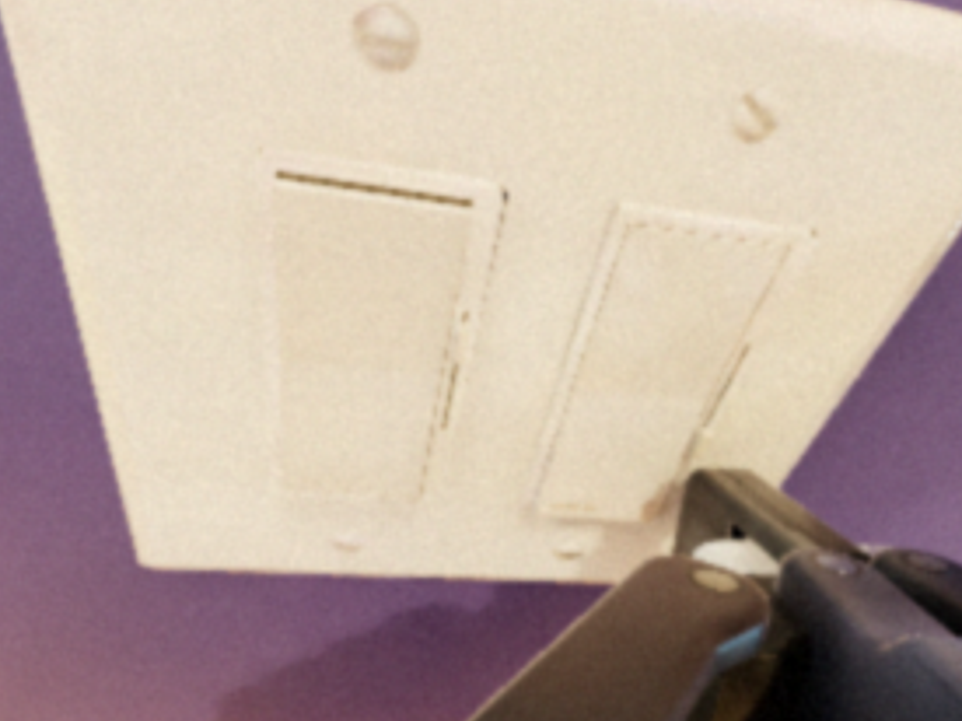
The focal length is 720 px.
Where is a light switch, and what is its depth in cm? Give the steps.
Location: (383, 278)
Edge pixels: (280, 333), (443, 356)
Apparent size = √((443 - 280)² + (356 - 333)²) = 165 px
Physical size ≈ 2.4 cm
Distance = focal length × physical size / apparent size = 720 × 2.4 / 165 = 10.5 cm
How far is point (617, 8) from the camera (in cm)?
8.1
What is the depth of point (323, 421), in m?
0.119
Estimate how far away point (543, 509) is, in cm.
13.7
